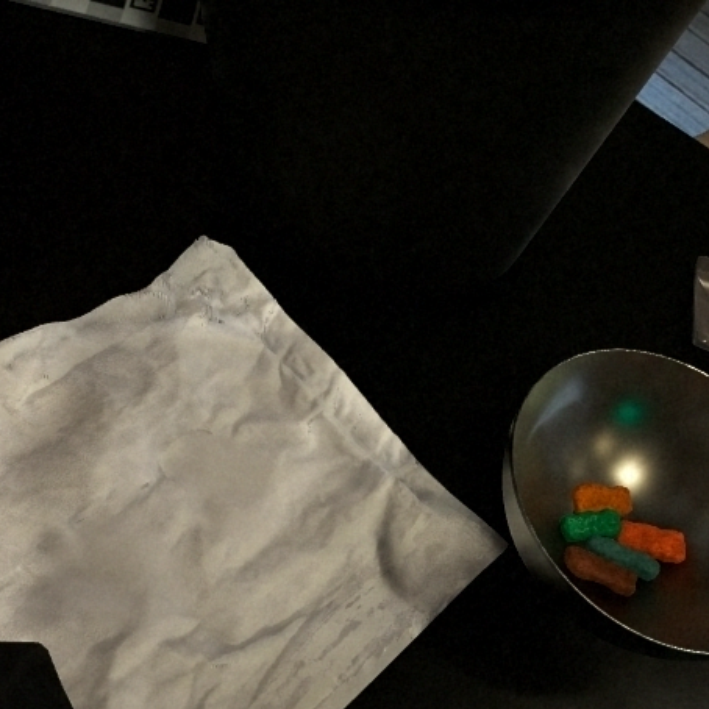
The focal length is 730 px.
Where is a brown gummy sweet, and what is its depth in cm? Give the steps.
Location: (587, 570)
Opposite edges: (565, 556), (635, 586)
Apparent span = sqrt((635 - 565)^2 + (586 - 556)^2) = 76 px
Actual span: about 3.0 cm
Depth = focal length * actual span / apparent span = 730 * 3.0 / 76 = 28.8 cm
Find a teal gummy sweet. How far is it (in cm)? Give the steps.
Location: (616, 552)
Opposite edges: (588, 538), (658, 573)
Apparent span = sqrt((658 - 588)^2 + (573 - 538)^2) = 78 px
Actual span: about 3.0 cm
Depth = focal length * actual span / apparent span = 730 * 3.0 / 78 = 28.1 cm
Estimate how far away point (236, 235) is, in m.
0.367
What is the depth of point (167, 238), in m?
0.355
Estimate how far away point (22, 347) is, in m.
0.287
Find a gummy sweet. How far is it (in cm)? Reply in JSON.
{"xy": [672, 552], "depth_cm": 30.2}
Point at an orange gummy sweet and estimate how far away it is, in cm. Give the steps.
Location: (608, 497)
Opposite edges: (571, 496), (630, 502)
Apparent span = sqrt((630 - 571)^2 + (502 - 496)^2) = 59 px
Actual span: about 2.7 cm
Depth = focal length * actual span / apparent span = 730 * 2.7 / 59 = 33.4 cm
